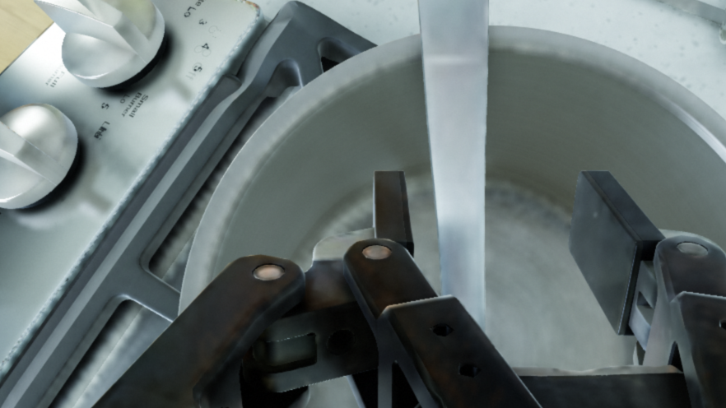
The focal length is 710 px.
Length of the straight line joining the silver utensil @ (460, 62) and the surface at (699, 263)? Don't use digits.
ten centimetres
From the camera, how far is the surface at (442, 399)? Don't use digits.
eight centimetres
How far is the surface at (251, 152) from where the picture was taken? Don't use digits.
twenty centimetres
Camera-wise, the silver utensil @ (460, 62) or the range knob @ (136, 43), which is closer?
the silver utensil
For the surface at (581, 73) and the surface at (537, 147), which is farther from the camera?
the surface at (537, 147)
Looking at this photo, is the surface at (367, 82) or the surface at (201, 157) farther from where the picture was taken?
the surface at (201, 157)
